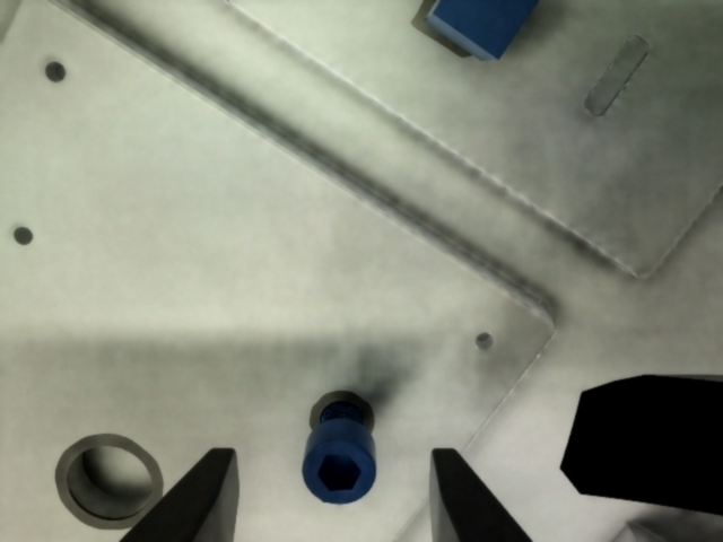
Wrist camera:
the spot at <669, 279> side relative to gripper (left/right):
right
alignment offset from the gripper axis to the spot at <693, 539> (inches; count right and down as positive):
(3.1, 1.4)
horizontal and vertical gripper correction for the spot at <695, 358> (inches; count right and down as positive):
(2.9, -0.3)
the spot at <669, 279> offset above or below gripper aim (wrist camera) (inches; positive means down):
-0.9
forward fingertip travel left to the spot at <669, 279> (inches):
1.1
